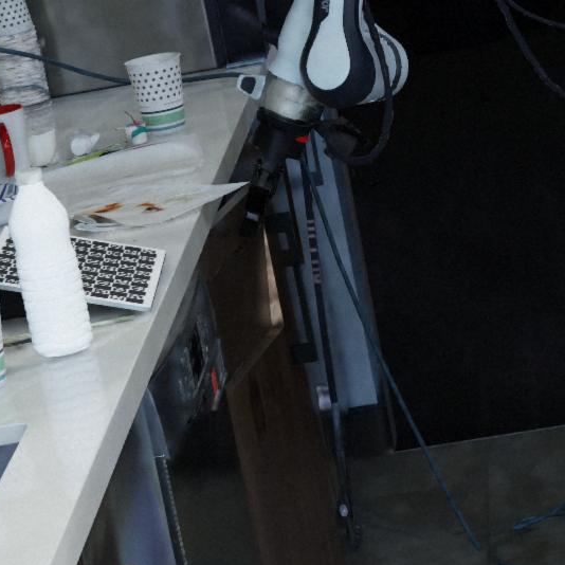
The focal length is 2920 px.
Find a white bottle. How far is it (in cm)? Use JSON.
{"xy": [42, 293], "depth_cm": 310.6}
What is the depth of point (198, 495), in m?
3.336
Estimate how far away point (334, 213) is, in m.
5.519
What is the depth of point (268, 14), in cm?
499.0
